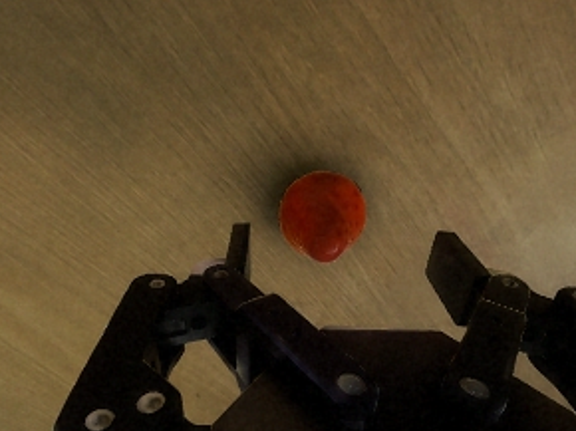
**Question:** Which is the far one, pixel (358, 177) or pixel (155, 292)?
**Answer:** pixel (358, 177)

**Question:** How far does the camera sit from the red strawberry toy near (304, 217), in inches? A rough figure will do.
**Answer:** 7

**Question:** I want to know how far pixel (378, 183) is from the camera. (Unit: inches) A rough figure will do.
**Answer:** 8

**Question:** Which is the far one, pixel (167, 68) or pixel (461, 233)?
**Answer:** pixel (461, 233)

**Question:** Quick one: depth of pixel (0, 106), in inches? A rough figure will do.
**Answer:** 7

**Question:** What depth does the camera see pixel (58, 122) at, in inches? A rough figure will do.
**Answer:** 8

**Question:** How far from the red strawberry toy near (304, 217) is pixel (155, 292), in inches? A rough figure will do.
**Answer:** 3

